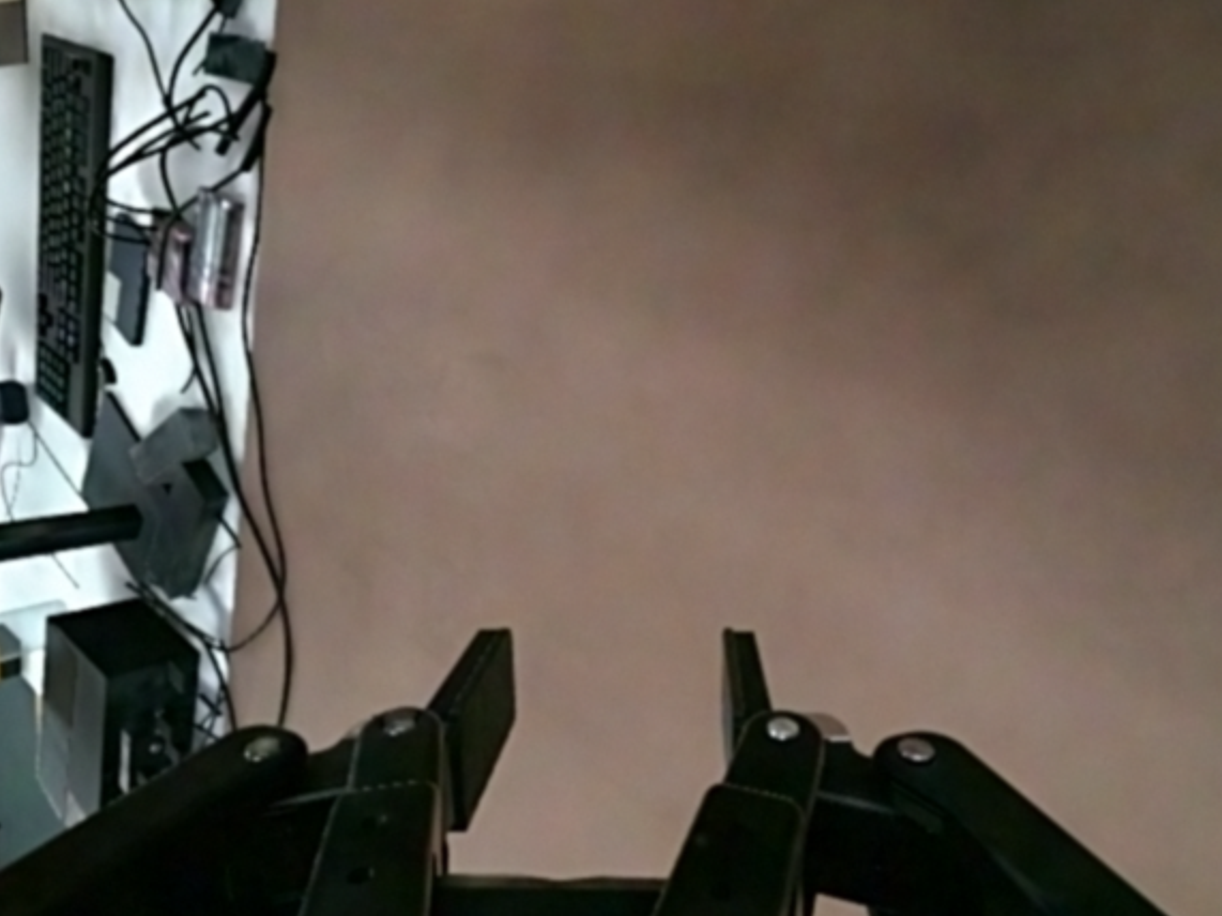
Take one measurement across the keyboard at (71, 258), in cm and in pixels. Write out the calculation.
True size ≈ 42.9 cm
Edges: (66, 425), (78, 43)
Size in pixels = √((78 − 66)² + (425 − 43)²) = 382 px
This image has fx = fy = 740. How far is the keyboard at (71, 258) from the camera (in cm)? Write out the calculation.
Depth = focal length × true size / size in pixels = 740 × 42.9 / 382 = 83.1 cm
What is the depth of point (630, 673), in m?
0.48
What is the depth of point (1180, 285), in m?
0.30
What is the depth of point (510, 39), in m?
0.47
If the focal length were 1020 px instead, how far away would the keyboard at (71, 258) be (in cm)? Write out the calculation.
Depth = focal length × true size / size in pixels = 1020 × 42.9 / 382 = 114.5 cm
